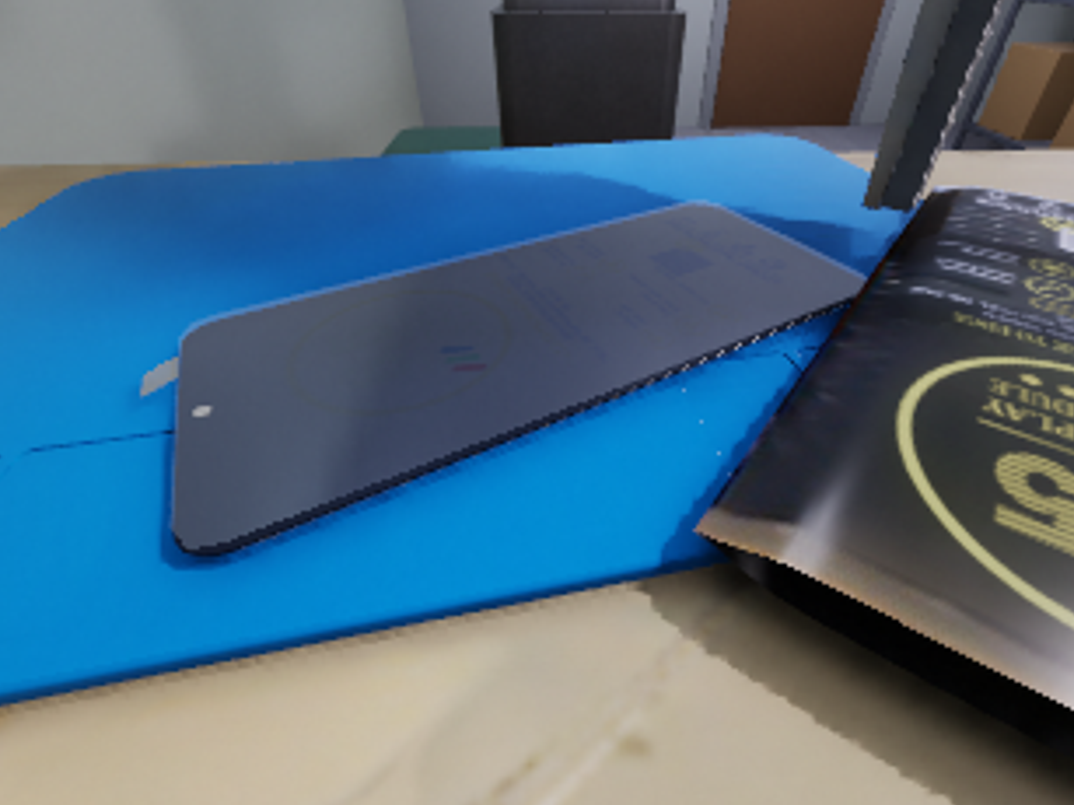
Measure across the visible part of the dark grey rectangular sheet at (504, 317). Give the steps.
Real size ≈ 14.8 cm
Edges: (175, 446), (754, 220)
Size in pixels = sqrt((754 - 175)^2 + (446 - 220)^2) = 622 px
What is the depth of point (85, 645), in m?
0.07
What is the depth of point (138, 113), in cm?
100.6
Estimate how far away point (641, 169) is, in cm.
21.0
